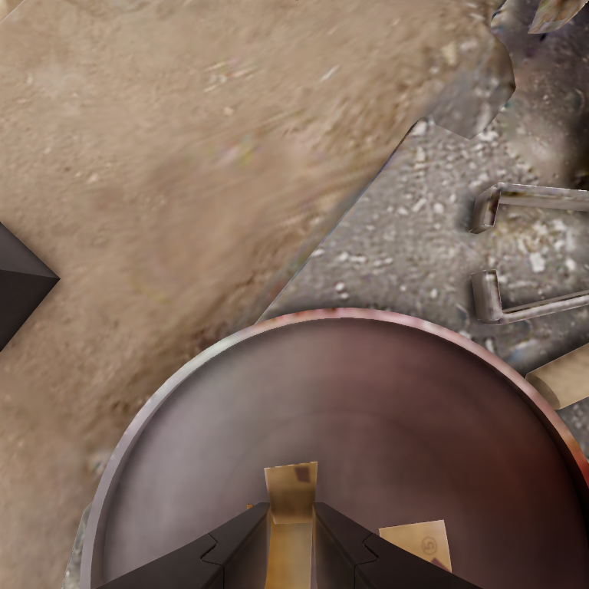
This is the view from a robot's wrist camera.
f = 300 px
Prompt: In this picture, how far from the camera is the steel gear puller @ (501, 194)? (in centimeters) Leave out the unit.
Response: 13.4

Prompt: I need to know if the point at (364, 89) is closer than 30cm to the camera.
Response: yes

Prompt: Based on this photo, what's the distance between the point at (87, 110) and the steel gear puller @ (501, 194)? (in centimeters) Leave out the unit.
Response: 30.0

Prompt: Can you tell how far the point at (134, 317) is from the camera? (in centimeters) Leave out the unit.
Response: 18.9

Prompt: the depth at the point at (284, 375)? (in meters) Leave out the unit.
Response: 0.124

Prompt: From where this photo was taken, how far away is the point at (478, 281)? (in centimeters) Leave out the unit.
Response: 13.5

